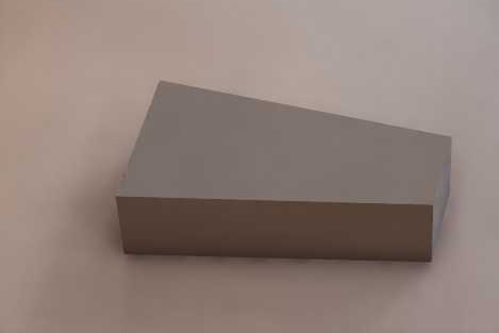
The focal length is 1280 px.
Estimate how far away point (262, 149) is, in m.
0.60
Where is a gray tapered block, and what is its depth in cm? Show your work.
Location: (349, 200)
Opposite edges: (127, 164), (441, 225)
Apparent size = sqrt((441 - 127)**2 + (225 - 164)**2) = 320 px
Physical size ~ 14.8 cm
Distance = focal length * physical size / apparent size = 1280 * 14.8 / 320 = 59.2 cm
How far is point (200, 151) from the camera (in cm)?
60.1
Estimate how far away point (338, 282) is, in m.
0.59
